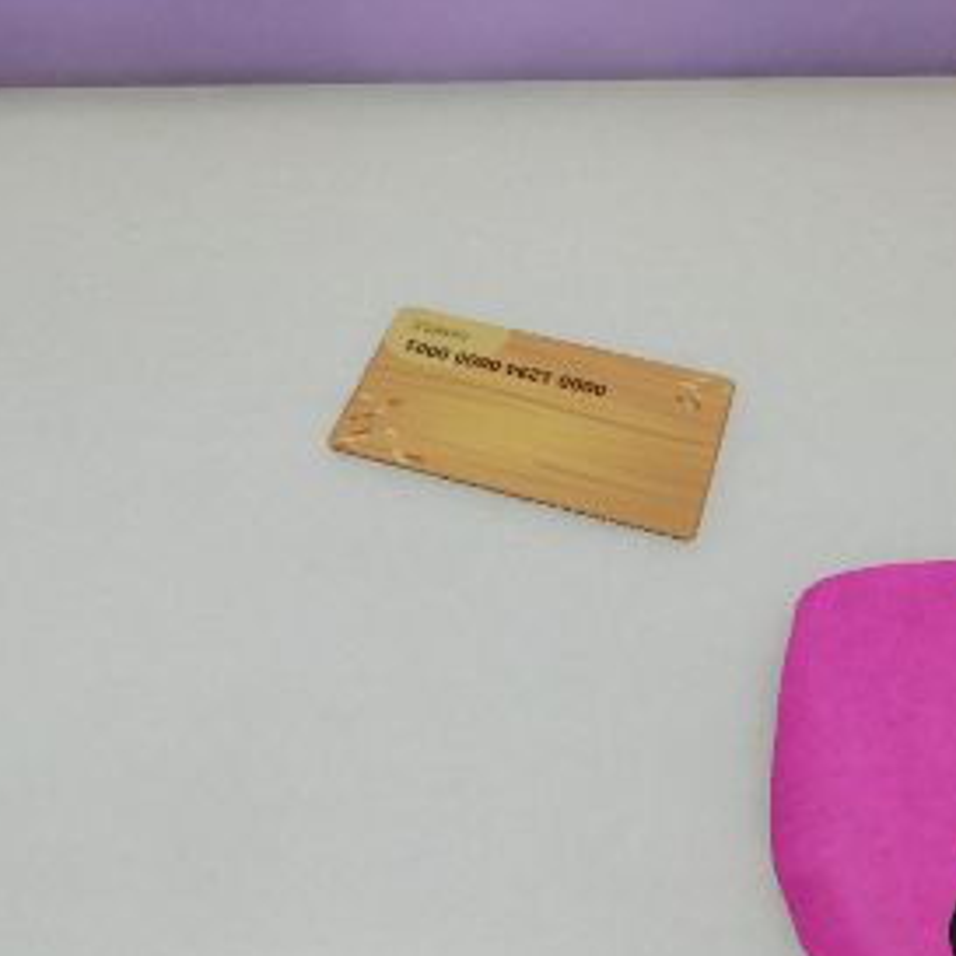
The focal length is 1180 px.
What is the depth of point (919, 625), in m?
0.236
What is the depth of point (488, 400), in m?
0.283
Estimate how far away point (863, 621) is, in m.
0.238
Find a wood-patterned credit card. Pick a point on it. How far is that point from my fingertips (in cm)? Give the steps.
Where the fingertips would meet: at (439, 881), depth: about 11.2 cm
Wood-patterned credit card: at (537, 435), depth: about 27.6 cm
Forward = object depth - fingertip depth = 27.6 - 11.2 = 16.4 cm
Right of the fingertips: about 3.0 cm
Down from the fingertips: about -6.2 cm
Total distance = sqrt(forward^2 + right^2 + down^2) = sqrt(16.4^2 + 3.0^2 + (-6.2)^2) = 17.8 cm
